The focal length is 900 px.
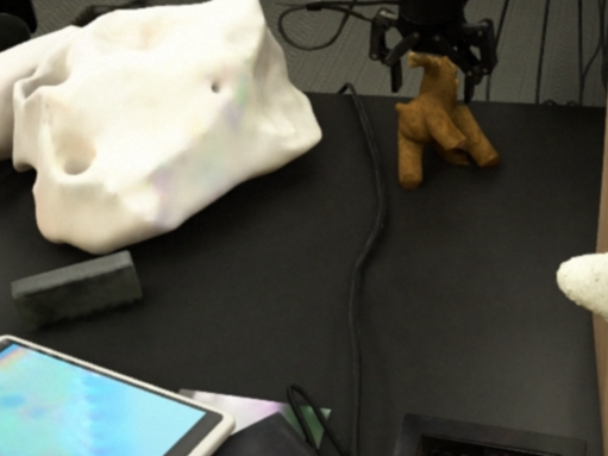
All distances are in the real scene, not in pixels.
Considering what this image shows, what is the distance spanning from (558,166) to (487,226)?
140 mm

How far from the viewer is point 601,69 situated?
101.40 inches

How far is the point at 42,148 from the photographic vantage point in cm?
102.9

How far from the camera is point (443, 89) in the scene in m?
1.103

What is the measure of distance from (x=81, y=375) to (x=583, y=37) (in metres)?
2.274

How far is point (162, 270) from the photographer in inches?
40.09

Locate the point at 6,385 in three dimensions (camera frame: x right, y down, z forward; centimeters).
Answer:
(-27.4, 14.4, 83.2)

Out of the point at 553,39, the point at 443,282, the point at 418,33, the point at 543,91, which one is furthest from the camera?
the point at 553,39

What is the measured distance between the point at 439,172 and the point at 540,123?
160 millimetres

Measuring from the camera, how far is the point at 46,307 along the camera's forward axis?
95.1 centimetres

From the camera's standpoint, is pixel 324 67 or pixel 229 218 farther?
pixel 324 67

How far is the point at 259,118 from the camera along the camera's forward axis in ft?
3.518

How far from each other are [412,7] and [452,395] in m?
0.433

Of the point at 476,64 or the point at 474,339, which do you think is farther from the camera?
the point at 476,64

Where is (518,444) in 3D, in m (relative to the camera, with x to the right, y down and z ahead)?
(0.184, 0.186, 0.779)

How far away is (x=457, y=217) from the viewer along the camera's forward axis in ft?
3.364

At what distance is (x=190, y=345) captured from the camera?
0.922 meters
